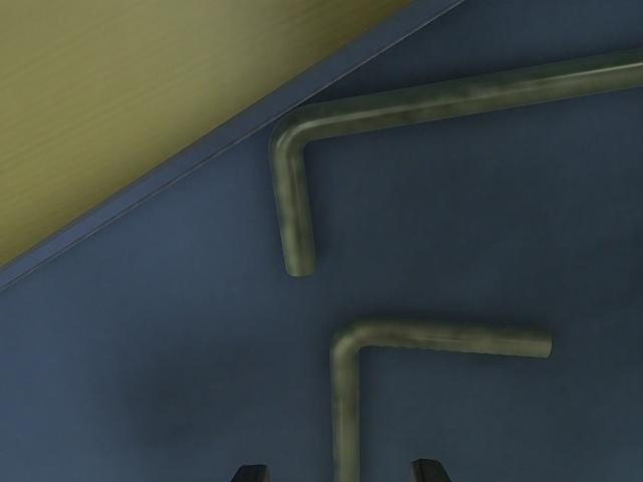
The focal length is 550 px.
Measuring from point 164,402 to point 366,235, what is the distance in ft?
0.181

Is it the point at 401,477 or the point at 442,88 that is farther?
the point at 401,477

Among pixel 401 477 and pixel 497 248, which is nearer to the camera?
pixel 497 248

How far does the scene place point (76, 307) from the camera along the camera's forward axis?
100 mm

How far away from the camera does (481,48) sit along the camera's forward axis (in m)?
0.076

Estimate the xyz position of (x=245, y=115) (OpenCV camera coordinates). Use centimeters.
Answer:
(-0.5, -0.9, 4.0)

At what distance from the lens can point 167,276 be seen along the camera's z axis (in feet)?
0.314

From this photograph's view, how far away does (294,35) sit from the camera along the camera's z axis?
0.079 meters

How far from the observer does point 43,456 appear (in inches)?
4.69

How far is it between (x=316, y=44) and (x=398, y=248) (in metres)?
0.035

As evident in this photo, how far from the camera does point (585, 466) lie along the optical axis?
115 millimetres

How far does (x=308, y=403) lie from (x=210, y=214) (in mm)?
44

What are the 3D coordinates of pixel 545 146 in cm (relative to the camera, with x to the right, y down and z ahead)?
(3.4, -1.4, 8.2)

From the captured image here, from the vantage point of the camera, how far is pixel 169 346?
4.07 inches

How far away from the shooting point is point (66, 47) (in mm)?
80

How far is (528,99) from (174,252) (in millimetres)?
60

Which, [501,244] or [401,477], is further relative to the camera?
[401,477]
